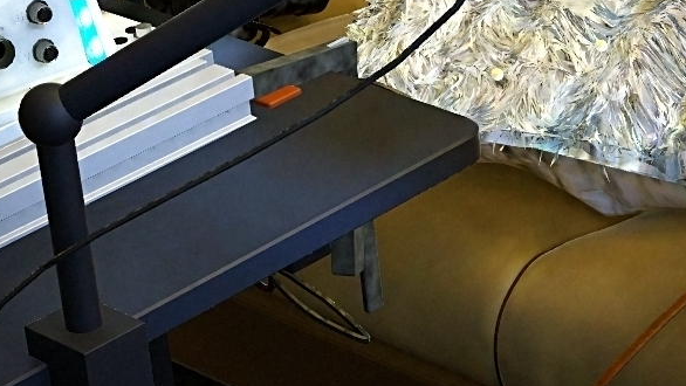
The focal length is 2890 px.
Say whether point <48, 256> is located less than 1 meter from the camera that shot this. Answer in JSON. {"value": false}
For this photo, is point <554, 14> or point <59, 152> closer to the camera? Answer in JSON. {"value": "point <59, 152>"}
How far does point <464, 262> lie from the point of view of this shot, in metres? Answer in JSON. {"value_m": 2.53}
Camera-to-point <617, 215> range, in metres? Answer in JSON. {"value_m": 2.59}
Tell me the distance from the viewpoint to point <308, 231>. I need it in metres. Answer in JSON. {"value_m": 1.95}
Depth reading at point <91, 98>, in metres? Answer in JSON. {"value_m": 1.72}
Any idea how far point <59, 152> is from point <464, 262>, in metres? Answer in JSON. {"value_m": 0.84}
What is the direct line distance between point <48, 256> and point <308, 231>, in metres? Answer in JSON. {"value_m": 0.18}
